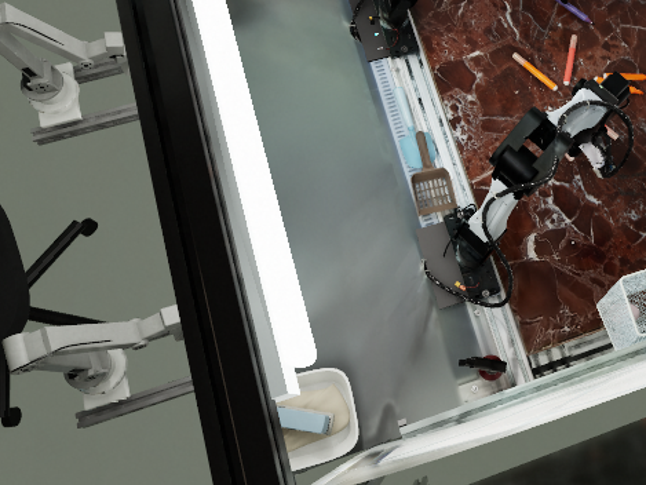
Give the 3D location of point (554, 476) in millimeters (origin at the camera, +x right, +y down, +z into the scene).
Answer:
(388, 384, 1062)

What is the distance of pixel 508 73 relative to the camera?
1520 mm

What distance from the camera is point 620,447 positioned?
1.084 meters

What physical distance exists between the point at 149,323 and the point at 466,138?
29.41 inches

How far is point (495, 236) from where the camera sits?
49.23 inches

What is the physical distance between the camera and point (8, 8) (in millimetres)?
1359

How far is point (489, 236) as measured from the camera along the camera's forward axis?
123.2 cm

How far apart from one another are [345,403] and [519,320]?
39.4 cm

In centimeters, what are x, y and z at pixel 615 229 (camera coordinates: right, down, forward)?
(66.1, -2.8, 138.6)

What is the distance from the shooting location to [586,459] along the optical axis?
1.101 metres

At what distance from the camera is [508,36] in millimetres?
1543

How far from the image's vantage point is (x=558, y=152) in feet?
3.321

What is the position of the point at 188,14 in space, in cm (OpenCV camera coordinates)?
(-10.0, -19.1, 58.8)

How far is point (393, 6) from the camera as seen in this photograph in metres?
1.478

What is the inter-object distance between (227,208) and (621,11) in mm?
1376

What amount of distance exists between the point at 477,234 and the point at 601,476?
0.518m
